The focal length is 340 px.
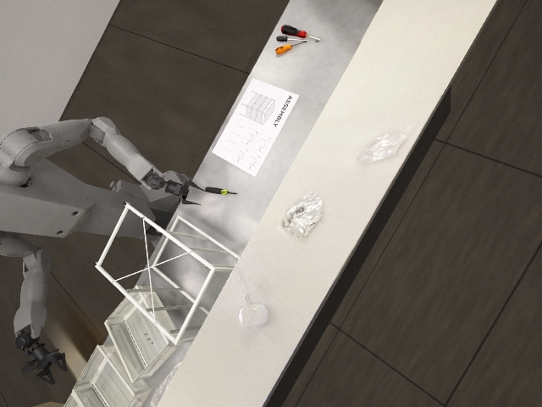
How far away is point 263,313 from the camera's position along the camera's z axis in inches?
39.39

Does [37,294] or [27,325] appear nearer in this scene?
[27,325]

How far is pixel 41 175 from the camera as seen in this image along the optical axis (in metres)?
1.477

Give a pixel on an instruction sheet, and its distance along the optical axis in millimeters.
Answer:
(251, 147), 1566 millimeters

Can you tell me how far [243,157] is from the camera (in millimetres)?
1574

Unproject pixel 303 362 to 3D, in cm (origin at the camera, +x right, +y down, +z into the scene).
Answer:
(18.3, 89.4, 192.2)

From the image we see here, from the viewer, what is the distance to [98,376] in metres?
1.705

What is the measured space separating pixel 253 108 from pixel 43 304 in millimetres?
1336

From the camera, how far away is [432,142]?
1.915 m

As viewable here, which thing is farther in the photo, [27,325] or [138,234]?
[138,234]

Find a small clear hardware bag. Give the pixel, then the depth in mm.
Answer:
(300, 226), 1023 mm

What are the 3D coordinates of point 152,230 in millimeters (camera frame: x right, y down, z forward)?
(-703, 159, 2033)

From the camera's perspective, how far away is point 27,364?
1.350m

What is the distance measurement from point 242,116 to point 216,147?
7.64 inches

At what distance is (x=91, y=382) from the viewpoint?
170.8cm

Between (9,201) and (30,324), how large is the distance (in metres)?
0.595

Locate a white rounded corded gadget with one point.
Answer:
[250, 311]

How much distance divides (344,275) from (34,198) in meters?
1.407

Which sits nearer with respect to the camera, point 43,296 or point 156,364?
point 156,364

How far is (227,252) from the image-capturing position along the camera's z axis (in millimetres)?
1486
